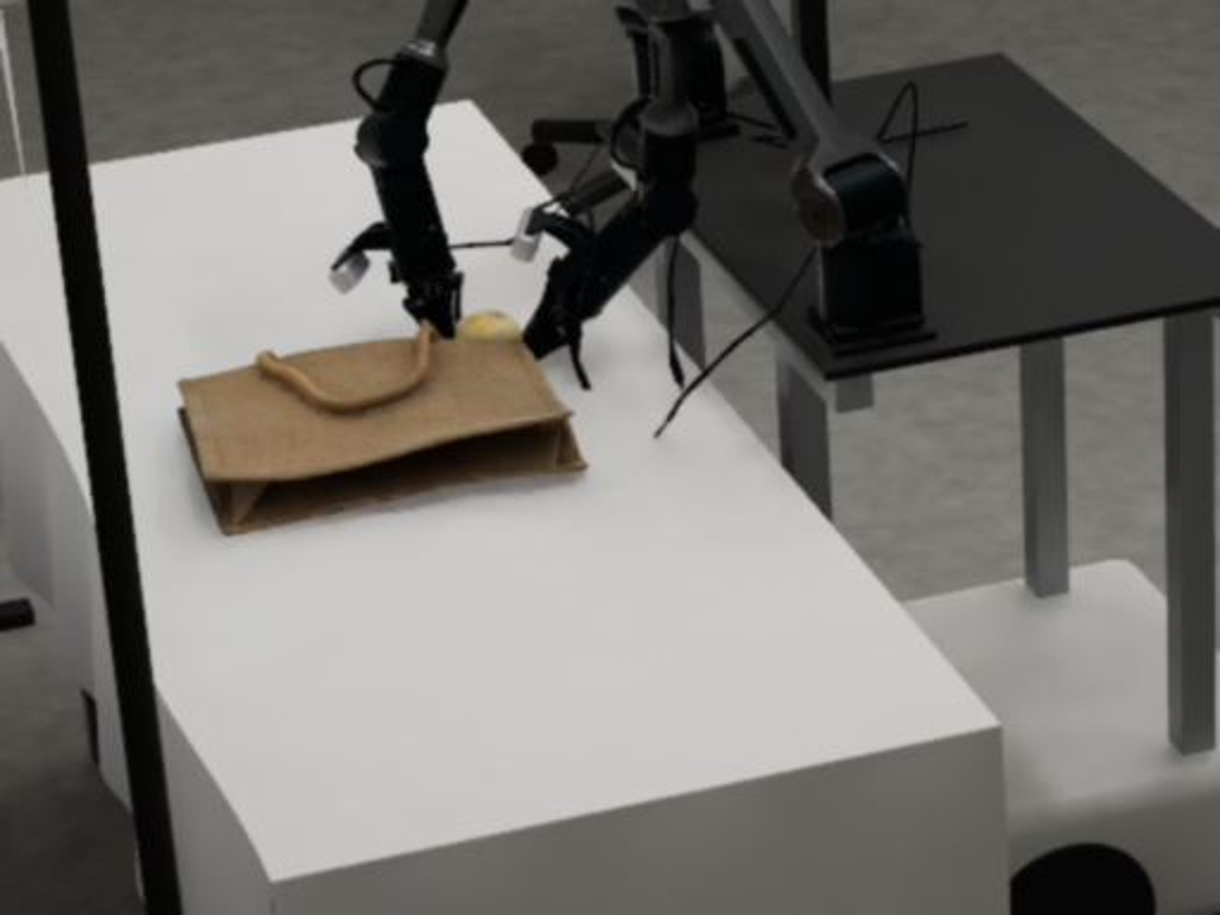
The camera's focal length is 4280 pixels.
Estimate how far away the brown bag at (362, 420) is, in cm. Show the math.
Physical span ≈ 36.5 cm
Edges: (190, 453), (549, 386)
Span in pixels = √((549 - 190)² + (453 - 386)²) = 365 px
Depth = focal length × physical span / span in pixels = 4280 × 36.5 / 365 = 428.0 cm
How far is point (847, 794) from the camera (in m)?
3.627
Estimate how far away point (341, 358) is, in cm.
428.9
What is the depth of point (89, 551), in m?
4.208
